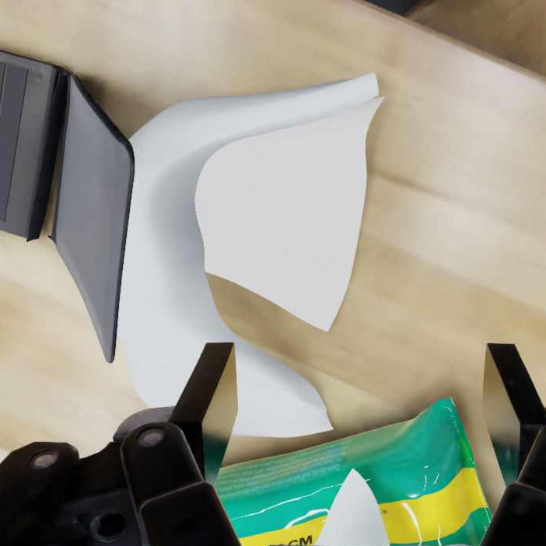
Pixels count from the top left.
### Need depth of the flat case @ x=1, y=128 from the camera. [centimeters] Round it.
Roughly 33 cm

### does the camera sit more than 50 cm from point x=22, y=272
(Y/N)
N

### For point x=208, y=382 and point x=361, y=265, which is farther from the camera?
Point x=361, y=265

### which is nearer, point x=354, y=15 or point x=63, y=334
Point x=354, y=15

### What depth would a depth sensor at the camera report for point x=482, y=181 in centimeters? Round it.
Roughly 27 cm

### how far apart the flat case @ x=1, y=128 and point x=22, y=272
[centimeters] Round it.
Roughly 8 cm

